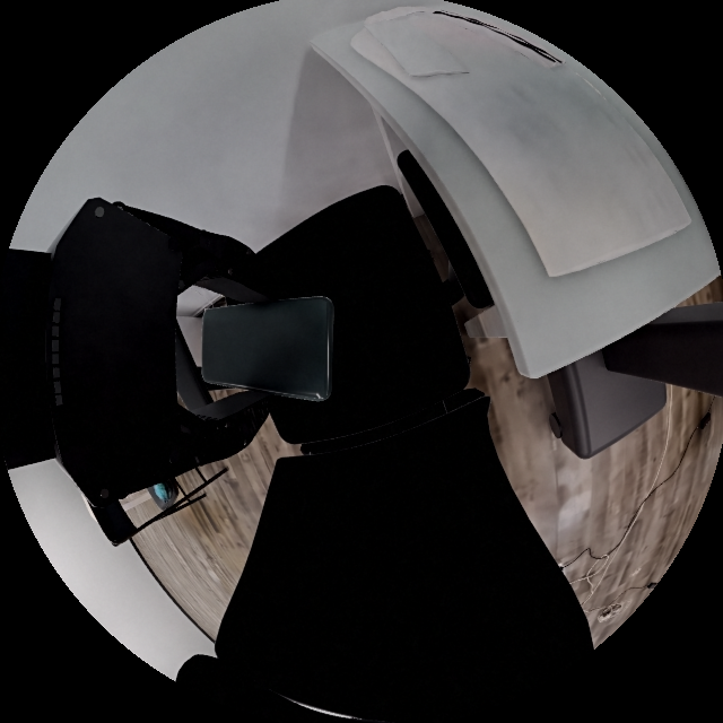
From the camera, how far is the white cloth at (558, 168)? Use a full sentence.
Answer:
From the viewpoint of this photo, the white cloth at (558, 168) is 113 millimeters away.
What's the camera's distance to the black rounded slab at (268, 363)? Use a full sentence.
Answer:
The image puts the black rounded slab at (268, 363) at a depth of 162 millimeters.
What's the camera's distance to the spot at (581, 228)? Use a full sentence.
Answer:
Measured from the camera, the spot at (581, 228) is 118 millimeters away.
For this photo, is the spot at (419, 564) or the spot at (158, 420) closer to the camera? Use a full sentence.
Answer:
Between the spot at (419, 564) and the spot at (158, 420), the one more in the foreground is the spot at (158, 420).
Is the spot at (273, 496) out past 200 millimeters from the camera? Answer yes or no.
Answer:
Yes.
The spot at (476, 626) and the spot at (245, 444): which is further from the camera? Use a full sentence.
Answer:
In terms of distance to the camera, between the spot at (476, 626) and the spot at (245, 444) the larger belongs to the spot at (476, 626).
